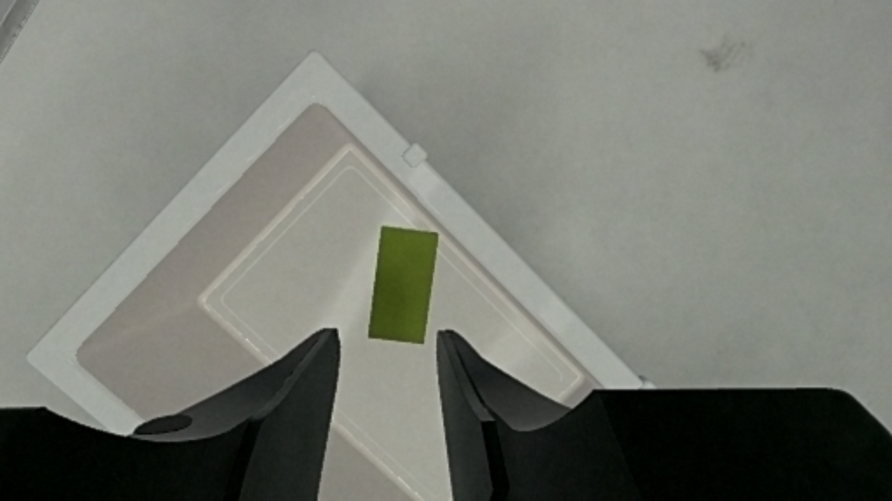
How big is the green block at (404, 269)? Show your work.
True size ≈ 5.0 cm
Endpoints: (396, 341), (410, 229)
Apparent size = √((410 − 396)² + (341 − 229)²) = 113 px
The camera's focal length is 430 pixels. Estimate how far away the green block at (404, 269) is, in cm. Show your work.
Depth = focal length × true size / apparent size = 430 × 5.0 / 113 = 19.0 cm
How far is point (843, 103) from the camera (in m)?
0.204
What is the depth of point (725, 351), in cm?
21.6
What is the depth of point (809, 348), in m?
0.217
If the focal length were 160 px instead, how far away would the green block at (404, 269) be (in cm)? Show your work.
Depth = focal length × true size / apparent size = 160 × 5.0 / 113 = 7.1 cm
